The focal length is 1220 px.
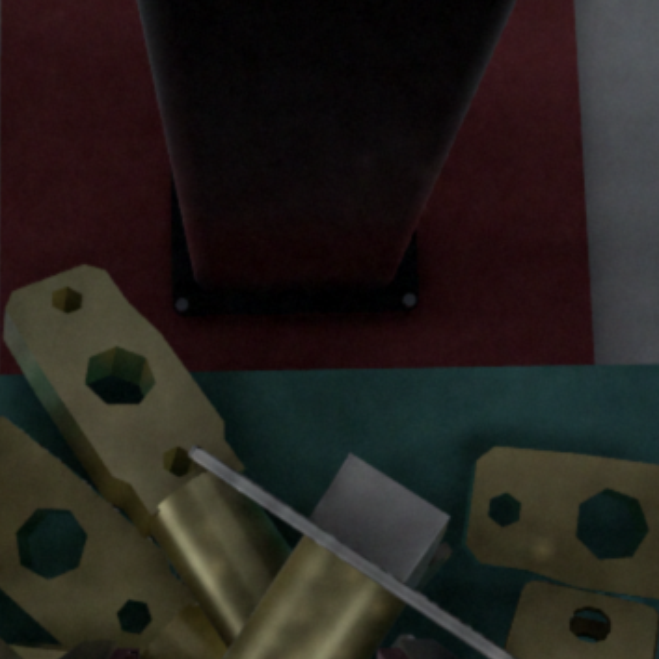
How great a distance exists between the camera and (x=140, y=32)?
1.012 meters

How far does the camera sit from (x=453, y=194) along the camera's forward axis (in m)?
0.998

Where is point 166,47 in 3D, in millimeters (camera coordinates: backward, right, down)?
(-528, -69, -120)

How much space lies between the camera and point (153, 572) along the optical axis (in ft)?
0.711

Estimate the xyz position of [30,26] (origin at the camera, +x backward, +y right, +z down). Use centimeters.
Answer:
(-100.7, -24.4, -24.6)

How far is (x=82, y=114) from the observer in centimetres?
99.5

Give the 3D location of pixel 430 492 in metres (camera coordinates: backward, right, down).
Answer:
(-0.239, 0.020, 0.032)

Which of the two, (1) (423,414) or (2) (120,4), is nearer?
(1) (423,414)

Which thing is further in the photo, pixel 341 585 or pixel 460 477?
pixel 460 477

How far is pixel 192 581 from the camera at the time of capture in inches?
8.23

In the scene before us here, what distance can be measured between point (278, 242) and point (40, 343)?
0.601 meters

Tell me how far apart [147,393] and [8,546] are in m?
0.038

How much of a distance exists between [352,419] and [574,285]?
77.3cm

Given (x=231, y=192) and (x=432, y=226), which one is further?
(x=432, y=226)

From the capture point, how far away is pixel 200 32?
1.679 feet

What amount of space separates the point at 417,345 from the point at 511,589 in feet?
2.418

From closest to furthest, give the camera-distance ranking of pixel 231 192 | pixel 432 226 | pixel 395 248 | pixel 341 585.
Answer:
pixel 341 585 < pixel 231 192 < pixel 395 248 < pixel 432 226

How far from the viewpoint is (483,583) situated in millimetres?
236

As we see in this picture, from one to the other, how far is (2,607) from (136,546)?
34mm

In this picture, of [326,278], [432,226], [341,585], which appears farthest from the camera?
[432,226]

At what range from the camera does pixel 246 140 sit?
63.5cm

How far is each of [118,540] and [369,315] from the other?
76.1 cm

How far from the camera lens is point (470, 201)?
0.998 metres
